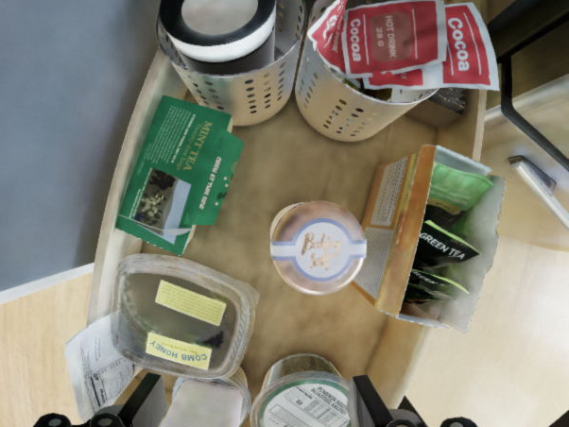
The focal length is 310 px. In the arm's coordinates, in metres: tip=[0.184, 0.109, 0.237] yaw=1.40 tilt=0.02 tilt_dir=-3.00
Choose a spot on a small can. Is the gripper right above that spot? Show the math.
Small can: at (315, 255)
Spot straight below the gripper: (263, 283)
Gap right in the image ≈ 0.036 m
Gap up in the image ≈ 0.054 m
Image right, in the arm's axes = (cos(yaw), sin(yaw)) = (cos(1.40), sin(1.40)) = (0.170, 0.985)
Image up, in the arm's axes = (-sin(yaw), cos(yaw)) = (-0.985, 0.170)
Move = gap right · image right + gap up · image up = 0.036 · (0.170, 0.985) + 0.054 · (-0.985, 0.170) = (-0.047, 0.045) m
Goal = tip + move = (0.184, 0.109) + (-0.047, 0.045) = (0.137, 0.154) m
Length of the move = √((-0.047)² + 0.045²) = 0.065 m
Lined up (within 0.02 m)? 0.065 ≥ 0.02, so no
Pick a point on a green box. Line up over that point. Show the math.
Green box: at (184, 197)
Spot straight below the gripper: (263, 283)
Gap right in the image ≈ -0.064 m
Gap up in the image ≈ 0.094 m
Image right, in the arm's axes = (cos(yaw), sin(yaw)) = (cos(1.40), sin(1.40)) = (0.170, 0.985)
Image up, in the arm's axes = (-sin(yaw), cos(yaw)) = (-0.985, 0.170)
Move = gap right · image right + gap up · image up = -0.064 · (0.170, 0.985) + 0.094 · (-0.985, 0.170) = (-0.103, -0.047) m
Goal = tip + move = (0.184, 0.109) + (-0.103, -0.047) = (0.081, 0.062) m
Length of the move = √((-0.103)² + (-0.047)²) = 0.113 m
Lined up before moving (within 0.02 m)? 0.113 ≥ 0.02, so no
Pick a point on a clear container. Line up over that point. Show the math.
Clear container: at (185, 332)
Spot straight below the gripper: (263, 283)
Gap right in the image ≈ -0.075 m
Gap up in the image ≈ -0.034 m
Image right, in the arm's axes = (cos(yaw), sin(yaw)) = (cos(1.40), sin(1.40)) = (0.170, 0.985)
Image up, in the arm's axes = (-sin(yaw), cos(yaw)) = (-0.985, 0.170)
Move = gap right · image right + gap up · image up = -0.075 · (0.170, 0.985) + (-0.034) · (-0.985, 0.170) = (0.021, -0.080) m
Goal = tip + move = (0.184, 0.109) + (0.021, -0.080) = (0.205, 0.029) m
Length of the move = √(0.021² + (-0.080)²) = 0.083 m
Lined up before moving (within 0.02 m)? 0.083 ≥ 0.02, so no
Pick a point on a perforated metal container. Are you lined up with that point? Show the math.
Perforated metal container: at (320, 84)
Spot straight below the gripper: (263, 283)
Gap right in the image ≈ 0.047 m
Gap up in the image ≈ 0.185 m
Image right, in the arm's axes = (cos(yaw), sin(yaw)) = (cos(1.40), sin(1.40)) = (0.170, 0.985)
Image up, in the arm's axes = (-sin(yaw), cos(yaw)) = (-0.985, 0.170)
Move = gap right · image right + gap up · image up = 0.047 · (0.170, 0.985) + 0.185 · (-0.985, 0.170) = (-0.174, 0.078) m
Goal = tip + move = (0.184, 0.109) + (-0.174, 0.078) = (0.010, 0.187) m
Length of the move = √((-0.174)² + 0.078²) = 0.191 m
Lined up (within 0.02 m)? 0.191 ≥ 0.02, so no
